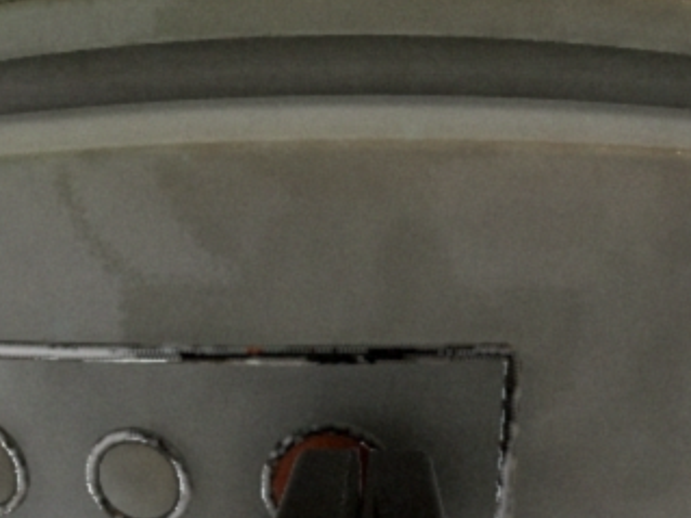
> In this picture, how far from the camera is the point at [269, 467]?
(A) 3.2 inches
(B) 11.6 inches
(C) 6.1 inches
A
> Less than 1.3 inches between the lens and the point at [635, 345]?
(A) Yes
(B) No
B
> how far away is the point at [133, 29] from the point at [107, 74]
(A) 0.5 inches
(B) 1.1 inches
A
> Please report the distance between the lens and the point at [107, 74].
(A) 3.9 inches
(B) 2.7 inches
A
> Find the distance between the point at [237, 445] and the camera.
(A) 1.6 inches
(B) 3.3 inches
B
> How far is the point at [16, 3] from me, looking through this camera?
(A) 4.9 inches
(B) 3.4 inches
B
